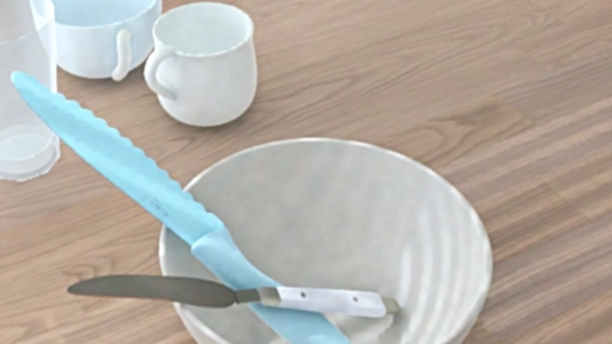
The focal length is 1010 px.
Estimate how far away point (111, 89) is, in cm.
89.3
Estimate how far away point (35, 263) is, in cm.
71.8
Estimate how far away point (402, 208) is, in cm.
67.0
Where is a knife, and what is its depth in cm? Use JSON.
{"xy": [145, 289], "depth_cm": 55.7}
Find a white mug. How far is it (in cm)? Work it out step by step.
Pixel: (211, 73)
Edges: (200, 3), (200, 125)
Size in pixels = 125 - 3 = 122 px
Physical size: about 10.6 cm
Depth = focal length * physical size / size in pixels = 1010 * 10.6 / 122 = 87.8 cm
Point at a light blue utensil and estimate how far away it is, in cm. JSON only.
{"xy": [136, 184], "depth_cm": 62.5}
